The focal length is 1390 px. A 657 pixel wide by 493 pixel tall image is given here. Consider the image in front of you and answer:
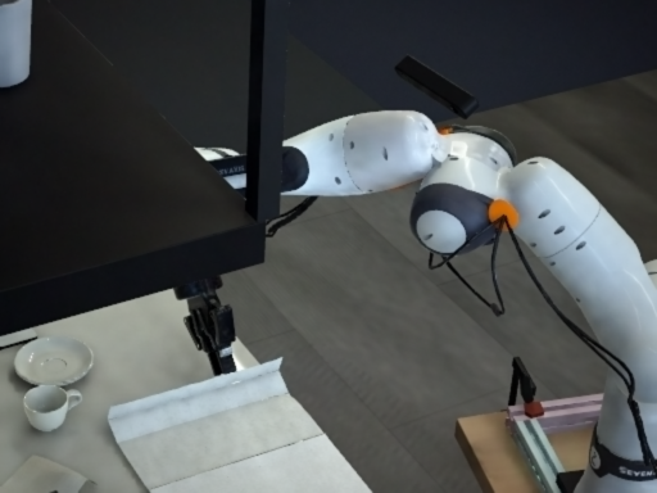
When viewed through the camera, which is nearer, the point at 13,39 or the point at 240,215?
the point at 240,215

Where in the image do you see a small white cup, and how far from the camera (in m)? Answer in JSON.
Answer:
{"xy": [37, 399], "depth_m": 2.055}

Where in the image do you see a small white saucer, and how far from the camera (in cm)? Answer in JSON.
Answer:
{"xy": [77, 361], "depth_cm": 216.5}

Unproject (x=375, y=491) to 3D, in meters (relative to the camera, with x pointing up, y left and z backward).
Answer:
(-0.566, -0.108, -3.209)

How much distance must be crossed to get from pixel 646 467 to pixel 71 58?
3.245 feet

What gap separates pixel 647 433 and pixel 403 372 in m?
1.665

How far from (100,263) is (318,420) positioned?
220.3 centimetres

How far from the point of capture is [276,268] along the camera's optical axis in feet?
12.929

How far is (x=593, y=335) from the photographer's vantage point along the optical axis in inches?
148.19

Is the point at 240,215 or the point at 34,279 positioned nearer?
the point at 34,279

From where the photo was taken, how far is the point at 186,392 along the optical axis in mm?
2070

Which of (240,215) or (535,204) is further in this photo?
(535,204)

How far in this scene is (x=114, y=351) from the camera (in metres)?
2.204

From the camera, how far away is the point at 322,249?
403.7 cm

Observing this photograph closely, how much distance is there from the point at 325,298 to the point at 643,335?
2.074 metres

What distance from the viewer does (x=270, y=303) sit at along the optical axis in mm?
3799

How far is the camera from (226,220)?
1322 millimetres

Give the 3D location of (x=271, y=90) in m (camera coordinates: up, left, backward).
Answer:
(0.140, 0.051, -1.249)

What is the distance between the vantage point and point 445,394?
3.517 meters
